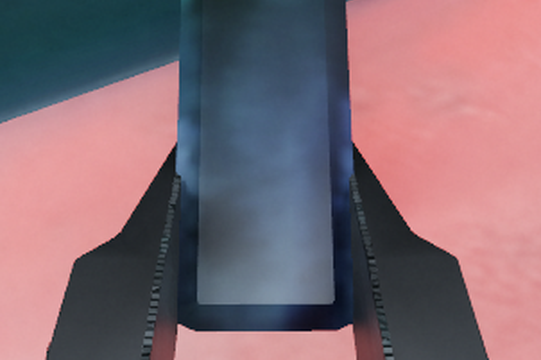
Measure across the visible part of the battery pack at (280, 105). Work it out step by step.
Physical span ~ 3.1 cm
Opposite edges: (177, 105), (351, 105)
Apparent span = 351 - 177 = 174 px
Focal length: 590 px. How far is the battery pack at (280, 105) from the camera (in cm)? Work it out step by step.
Distance from the camera = focal length * physical span / apparent span = 590 * 3.1 / 174 = 10.5 cm
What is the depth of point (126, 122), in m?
0.187
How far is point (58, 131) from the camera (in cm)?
18.6
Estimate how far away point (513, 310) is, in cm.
17.3
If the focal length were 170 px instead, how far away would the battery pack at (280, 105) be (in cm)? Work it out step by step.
Distance from the camera = focal length * physical span / apparent span = 170 * 3.1 / 174 = 3.0 cm
